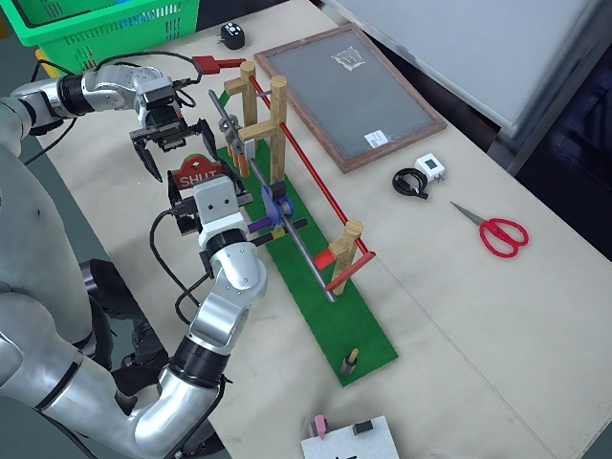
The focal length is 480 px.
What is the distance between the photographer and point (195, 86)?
1081 millimetres

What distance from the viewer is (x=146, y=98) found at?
65.1cm

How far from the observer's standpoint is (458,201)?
3.167ft

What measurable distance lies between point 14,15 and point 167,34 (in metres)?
0.312

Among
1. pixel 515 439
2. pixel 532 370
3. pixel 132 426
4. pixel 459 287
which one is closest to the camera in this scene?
pixel 132 426

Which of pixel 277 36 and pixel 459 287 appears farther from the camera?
pixel 277 36

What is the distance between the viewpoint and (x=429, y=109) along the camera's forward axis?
3.504 ft

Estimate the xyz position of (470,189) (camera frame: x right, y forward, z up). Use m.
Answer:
(0.336, 0.982, 0.081)

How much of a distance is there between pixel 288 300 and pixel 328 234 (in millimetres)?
153

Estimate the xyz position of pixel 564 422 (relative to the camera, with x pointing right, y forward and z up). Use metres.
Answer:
(0.408, 0.760, -0.304)

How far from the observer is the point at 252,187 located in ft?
3.077

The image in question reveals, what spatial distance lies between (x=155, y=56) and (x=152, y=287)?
0.586 meters

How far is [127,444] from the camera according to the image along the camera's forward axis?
1.694 feet

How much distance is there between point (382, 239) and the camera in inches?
35.79

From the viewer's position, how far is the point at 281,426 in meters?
0.730

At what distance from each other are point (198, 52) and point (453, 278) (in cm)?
77.6

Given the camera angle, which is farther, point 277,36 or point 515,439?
point 277,36
